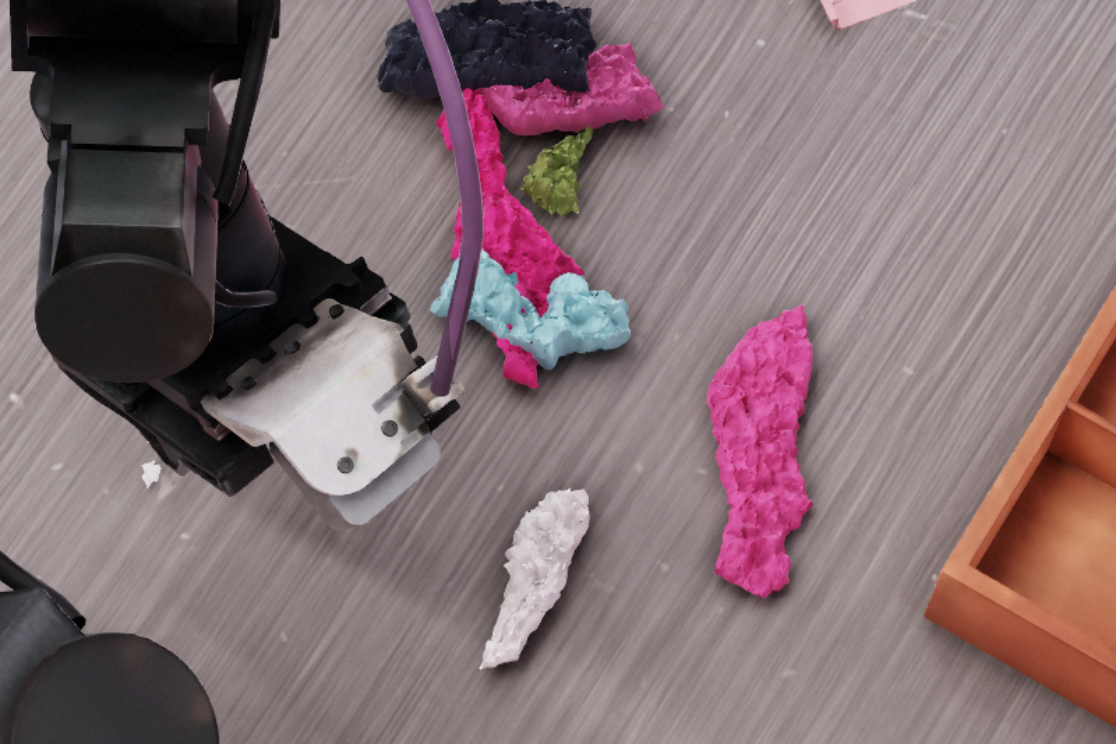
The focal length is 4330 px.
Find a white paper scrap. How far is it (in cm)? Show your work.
Position in the image: (569, 518)
Opposite edges: (496, 665), (566, 490)
Span in pixels = √((566 - 496)² + (665 - 490)²) = 188 px
True span ≈ 7.5 cm
Depth = focal length × true span / span in pixels = 4330 × 7.5 / 188 = 172.7 cm
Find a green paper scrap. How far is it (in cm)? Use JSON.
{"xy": [554, 183], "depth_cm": 171.7}
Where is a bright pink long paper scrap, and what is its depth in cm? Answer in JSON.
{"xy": [766, 504], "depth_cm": 166.1}
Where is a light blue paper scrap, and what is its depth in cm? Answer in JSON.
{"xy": [582, 314], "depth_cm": 168.1}
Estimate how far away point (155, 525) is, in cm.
165.0
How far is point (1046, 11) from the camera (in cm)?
177.9
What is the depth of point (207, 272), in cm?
136.8
